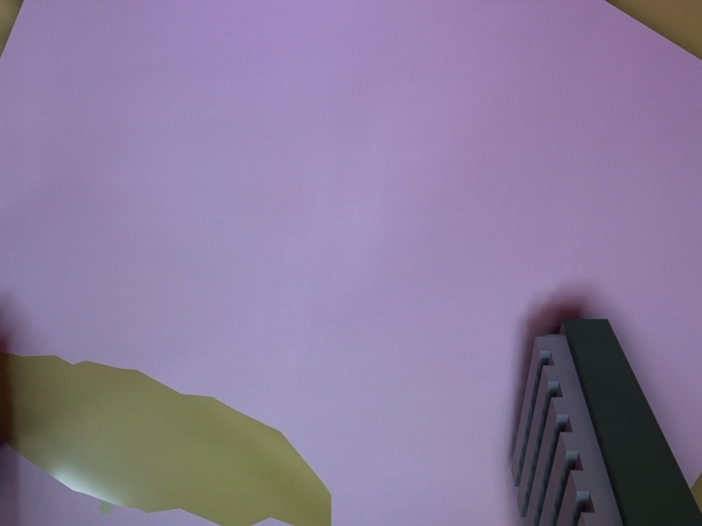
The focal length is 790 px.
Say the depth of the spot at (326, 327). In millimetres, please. 94 millimetres
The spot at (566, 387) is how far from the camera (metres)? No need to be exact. 0.07 metres
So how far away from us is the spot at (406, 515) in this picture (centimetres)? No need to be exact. 10 centimetres
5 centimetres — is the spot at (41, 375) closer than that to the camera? No
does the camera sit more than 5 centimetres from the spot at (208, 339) Yes
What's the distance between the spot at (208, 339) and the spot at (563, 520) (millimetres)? 46 millimetres
